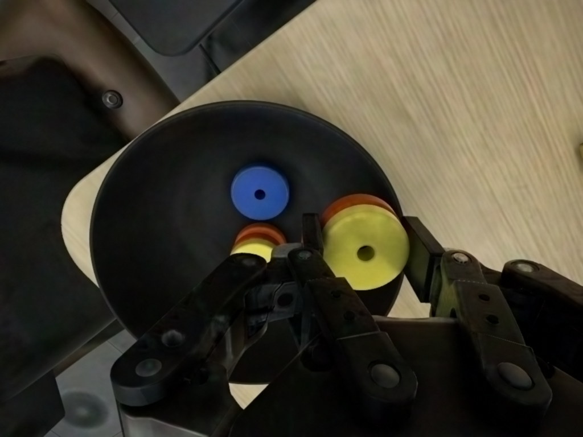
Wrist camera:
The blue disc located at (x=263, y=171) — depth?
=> Looks like 233mm.
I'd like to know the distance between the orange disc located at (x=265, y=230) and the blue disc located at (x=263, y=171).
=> I get 41mm.
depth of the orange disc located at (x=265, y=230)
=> The orange disc located at (x=265, y=230) sits about 250mm away.
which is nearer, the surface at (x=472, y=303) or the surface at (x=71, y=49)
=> The surface at (x=472, y=303) is closer to the camera.
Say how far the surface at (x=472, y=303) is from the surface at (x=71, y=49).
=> Just about 530mm.
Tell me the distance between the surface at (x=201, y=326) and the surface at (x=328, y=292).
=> Estimated: 33mm.
